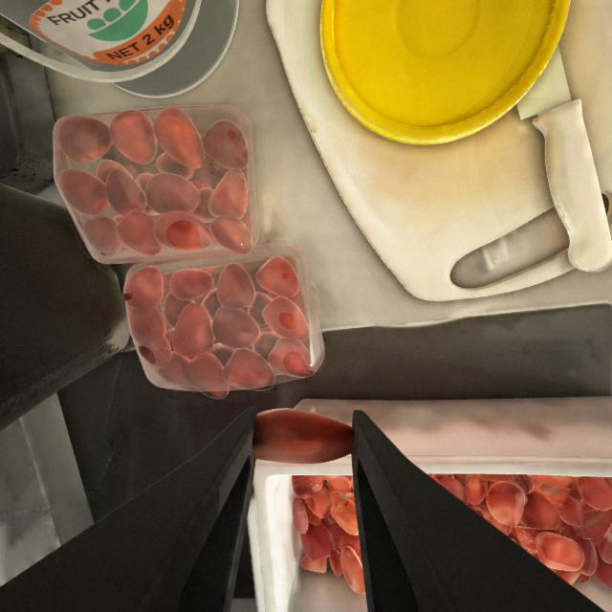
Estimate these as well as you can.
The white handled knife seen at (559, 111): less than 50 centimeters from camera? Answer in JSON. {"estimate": true}
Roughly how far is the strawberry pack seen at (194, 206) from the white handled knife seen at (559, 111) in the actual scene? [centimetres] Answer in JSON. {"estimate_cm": 26.3}
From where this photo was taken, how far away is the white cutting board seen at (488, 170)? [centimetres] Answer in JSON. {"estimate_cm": 25.9}
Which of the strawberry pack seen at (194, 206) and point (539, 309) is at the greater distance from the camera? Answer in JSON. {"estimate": "point (539, 309)"}
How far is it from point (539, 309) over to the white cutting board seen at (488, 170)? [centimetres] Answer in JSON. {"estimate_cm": 12.4}
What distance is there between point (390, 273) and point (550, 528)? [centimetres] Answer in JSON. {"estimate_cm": 23.1}
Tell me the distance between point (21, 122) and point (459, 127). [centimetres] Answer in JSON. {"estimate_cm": 33.3}
